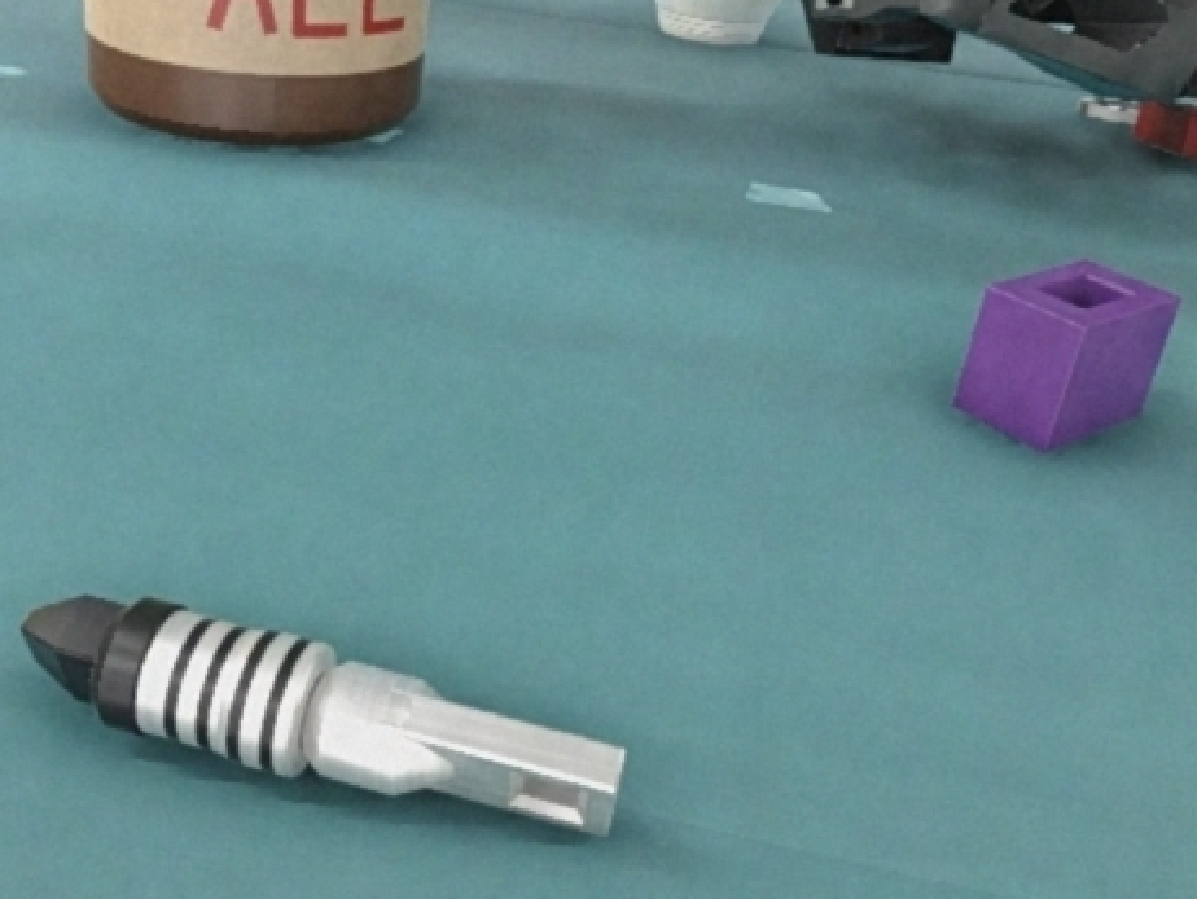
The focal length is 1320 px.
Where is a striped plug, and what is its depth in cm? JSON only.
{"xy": [480, 757], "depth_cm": 10.9}
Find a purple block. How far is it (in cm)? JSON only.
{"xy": [1035, 382], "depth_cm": 18.6}
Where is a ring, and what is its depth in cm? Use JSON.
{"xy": [1185, 138], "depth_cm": 33.1}
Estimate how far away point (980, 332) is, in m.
0.19
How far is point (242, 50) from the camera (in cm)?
26.5
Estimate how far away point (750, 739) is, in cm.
12.8
